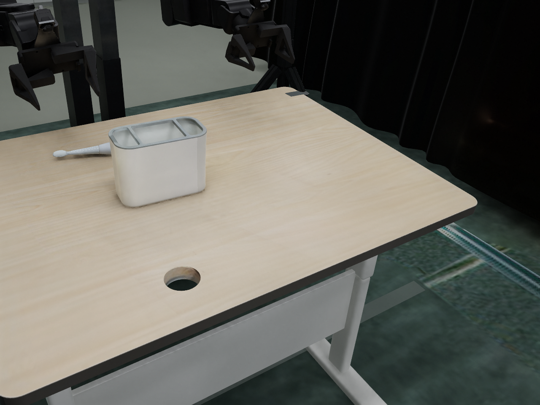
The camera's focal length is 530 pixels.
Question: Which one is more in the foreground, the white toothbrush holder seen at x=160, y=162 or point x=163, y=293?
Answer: Point x=163, y=293

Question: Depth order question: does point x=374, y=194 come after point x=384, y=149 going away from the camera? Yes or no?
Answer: No

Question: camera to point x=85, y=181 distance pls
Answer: 913 mm

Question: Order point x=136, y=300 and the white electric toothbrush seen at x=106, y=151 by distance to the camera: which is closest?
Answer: Point x=136, y=300

